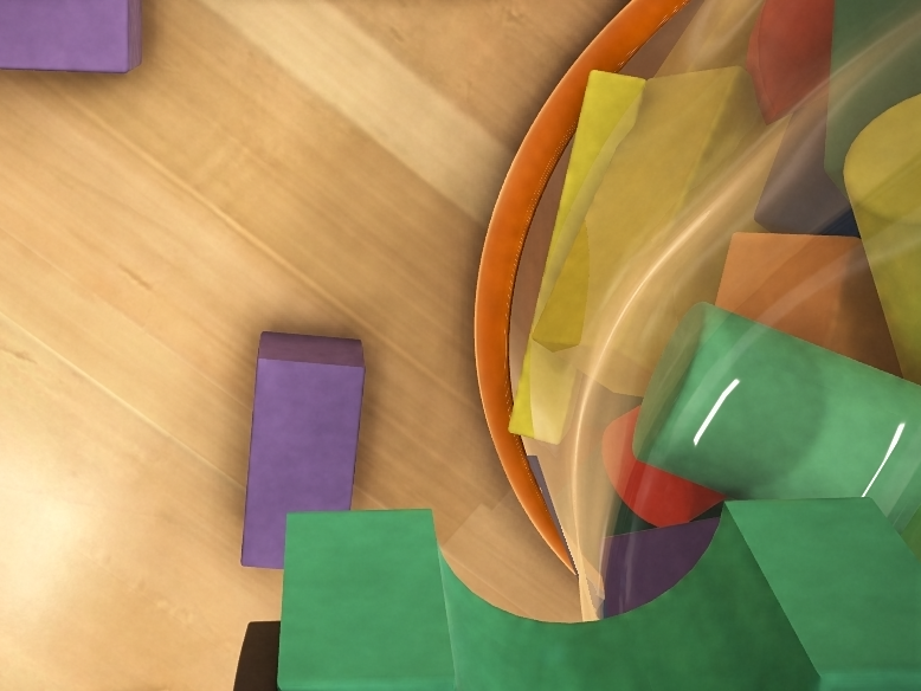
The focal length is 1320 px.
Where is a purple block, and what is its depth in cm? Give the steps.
Location: (295, 376)
Opposite edges: (249, 448), (356, 457)
Size in pixels = √((356 - 249)² + (457 - 448)²) = 107 px
Real size ≈ 3.7 cm
Depth = focal length · real size / size in pixels = 1320 · 3.7 / 107 = 45.6 cm
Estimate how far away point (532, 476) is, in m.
0.459
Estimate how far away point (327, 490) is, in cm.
45.6
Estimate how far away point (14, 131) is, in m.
0.453
